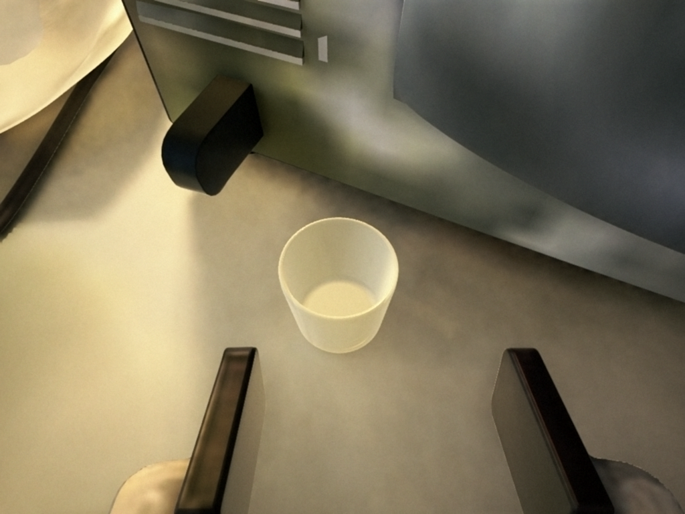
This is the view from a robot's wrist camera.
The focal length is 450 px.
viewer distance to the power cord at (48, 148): 22.2 centimetres.
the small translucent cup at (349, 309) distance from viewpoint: 17.9 centimetres.
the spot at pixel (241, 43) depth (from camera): 15.0 centimetres.
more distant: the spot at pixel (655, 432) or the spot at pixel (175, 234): The spot at pixel (175, 234).
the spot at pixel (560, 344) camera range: 17.5 centimetres.
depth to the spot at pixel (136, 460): 15.3 centimetres.
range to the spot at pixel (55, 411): 16.2 centimetres.
